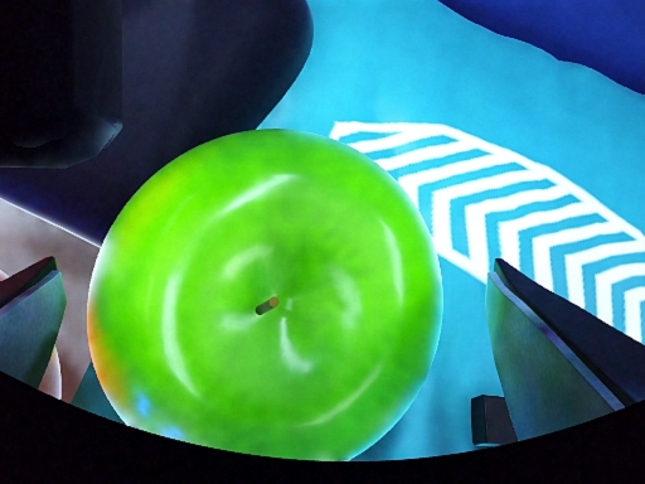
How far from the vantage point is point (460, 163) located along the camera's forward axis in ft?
0.642

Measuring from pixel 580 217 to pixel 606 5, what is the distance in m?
0.096

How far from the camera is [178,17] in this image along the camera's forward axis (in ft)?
0.535

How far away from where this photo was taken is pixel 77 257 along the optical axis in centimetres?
21.5

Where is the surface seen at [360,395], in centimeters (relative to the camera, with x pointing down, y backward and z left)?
(3.0, -12.3, -0.8)

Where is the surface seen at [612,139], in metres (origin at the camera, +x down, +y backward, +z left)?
(-0.038, -0.229, -0.106)

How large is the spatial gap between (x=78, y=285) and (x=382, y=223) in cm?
12.9

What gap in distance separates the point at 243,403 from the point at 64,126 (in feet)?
0.348

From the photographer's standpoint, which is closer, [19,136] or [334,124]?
[19,136]

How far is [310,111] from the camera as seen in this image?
19.2 centimetres

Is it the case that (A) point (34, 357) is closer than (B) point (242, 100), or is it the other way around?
(A) point (34, 357)

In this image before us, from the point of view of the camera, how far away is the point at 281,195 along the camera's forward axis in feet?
0.399

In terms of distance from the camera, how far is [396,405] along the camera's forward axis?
12.9 centimetres

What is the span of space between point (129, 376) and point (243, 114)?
0.280 feet

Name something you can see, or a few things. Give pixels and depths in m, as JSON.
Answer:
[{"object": "green apple", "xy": [313, 279], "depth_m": 0.125}]

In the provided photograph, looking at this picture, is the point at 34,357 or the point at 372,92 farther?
the point at 372,92

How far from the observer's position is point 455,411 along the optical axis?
16.6 centimetres

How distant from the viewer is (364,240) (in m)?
0.124
